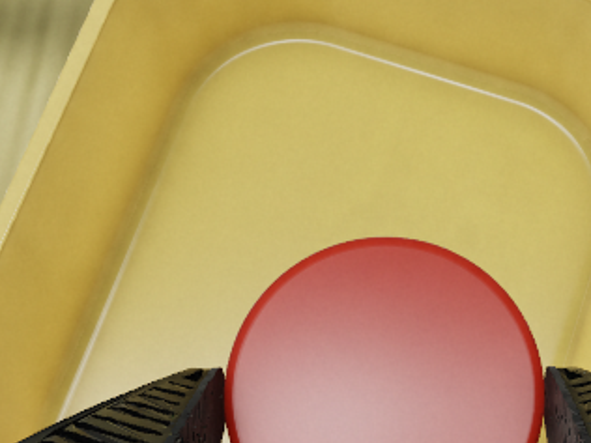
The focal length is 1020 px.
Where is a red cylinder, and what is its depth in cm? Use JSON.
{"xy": [427, 408], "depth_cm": 17.0}
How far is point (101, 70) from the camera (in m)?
0.28
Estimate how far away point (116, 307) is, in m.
0.31
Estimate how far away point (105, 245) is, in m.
0.31
